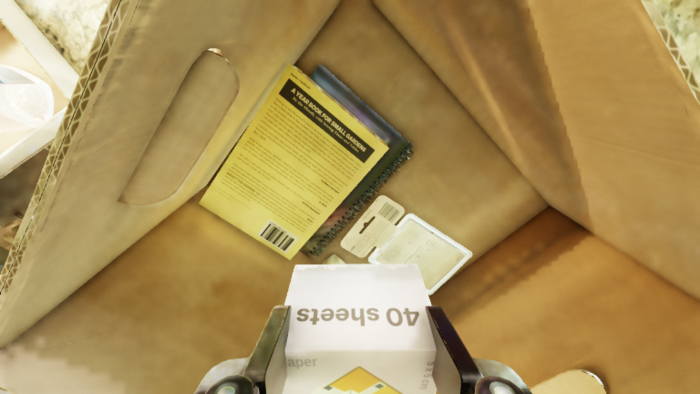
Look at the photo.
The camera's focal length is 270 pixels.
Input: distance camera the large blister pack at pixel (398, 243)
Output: 38.3 cm.
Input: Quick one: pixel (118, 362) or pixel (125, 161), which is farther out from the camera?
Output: Pixel (118, 362).
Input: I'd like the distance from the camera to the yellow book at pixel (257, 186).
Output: 32.6 cm.
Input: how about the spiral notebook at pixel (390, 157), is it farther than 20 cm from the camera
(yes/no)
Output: Yes.
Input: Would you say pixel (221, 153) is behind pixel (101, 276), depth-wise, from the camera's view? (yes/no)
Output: Yes.
